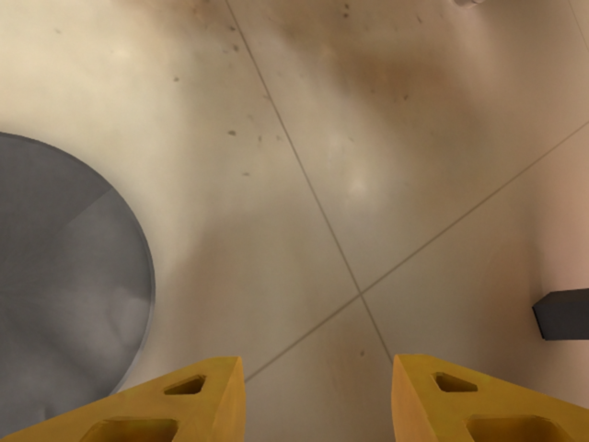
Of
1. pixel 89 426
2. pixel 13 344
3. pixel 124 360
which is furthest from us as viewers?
pixel 124 360

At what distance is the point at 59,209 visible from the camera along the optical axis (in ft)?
1.149

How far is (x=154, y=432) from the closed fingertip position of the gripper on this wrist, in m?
0.030

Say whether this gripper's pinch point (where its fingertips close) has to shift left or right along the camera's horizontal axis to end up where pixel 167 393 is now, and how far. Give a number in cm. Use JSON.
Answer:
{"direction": "left", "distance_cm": 2.2}

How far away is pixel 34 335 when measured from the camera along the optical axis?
13.02 inches

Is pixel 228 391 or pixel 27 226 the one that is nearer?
pixel 228 391

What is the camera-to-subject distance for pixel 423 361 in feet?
0.286

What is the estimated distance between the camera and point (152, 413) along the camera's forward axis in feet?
0.243

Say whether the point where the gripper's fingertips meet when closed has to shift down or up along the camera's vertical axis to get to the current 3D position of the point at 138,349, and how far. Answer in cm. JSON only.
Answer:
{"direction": "down", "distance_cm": 5.1}

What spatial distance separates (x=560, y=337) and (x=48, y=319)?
0.521m

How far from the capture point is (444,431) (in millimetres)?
68

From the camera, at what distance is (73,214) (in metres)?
0.354

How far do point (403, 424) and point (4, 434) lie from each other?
28.8 cm

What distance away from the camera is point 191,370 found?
8.7 centimetres

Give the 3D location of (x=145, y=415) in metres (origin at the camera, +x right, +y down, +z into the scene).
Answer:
(-0.019, 0.025, 0.074)

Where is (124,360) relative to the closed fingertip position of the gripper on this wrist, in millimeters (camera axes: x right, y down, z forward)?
(-106, 58, 249)

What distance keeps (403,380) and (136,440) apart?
3.9 cm

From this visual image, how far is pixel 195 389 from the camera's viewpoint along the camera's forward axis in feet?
0.281

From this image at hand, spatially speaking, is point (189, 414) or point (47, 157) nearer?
point (189, 414)

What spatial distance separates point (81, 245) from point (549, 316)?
0.496 meters

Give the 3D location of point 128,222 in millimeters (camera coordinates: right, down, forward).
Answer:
(-105, 1, 361)

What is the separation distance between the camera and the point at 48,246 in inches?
13.56

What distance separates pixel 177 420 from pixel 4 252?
299 mm

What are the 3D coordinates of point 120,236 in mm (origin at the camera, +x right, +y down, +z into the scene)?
(-110, 10, 363)

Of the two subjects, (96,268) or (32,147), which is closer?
(32,147)

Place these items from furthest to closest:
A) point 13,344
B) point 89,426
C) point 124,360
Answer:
point 124,360, point 13,344, point 89,426
